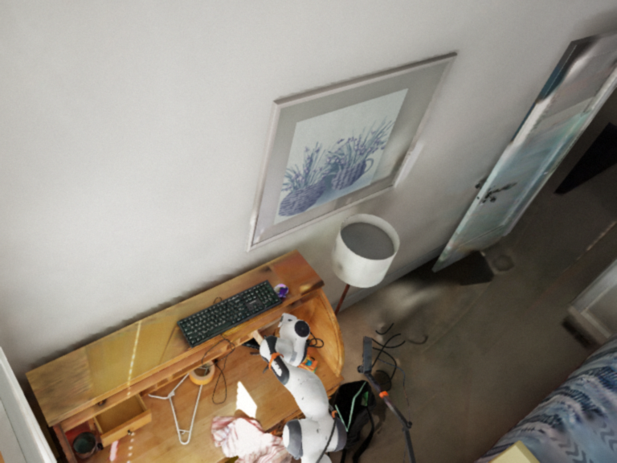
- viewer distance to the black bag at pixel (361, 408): 2.90 metres
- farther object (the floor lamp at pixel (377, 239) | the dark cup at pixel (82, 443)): The floor lamp
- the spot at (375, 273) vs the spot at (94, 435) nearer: The spot at (94, 435)
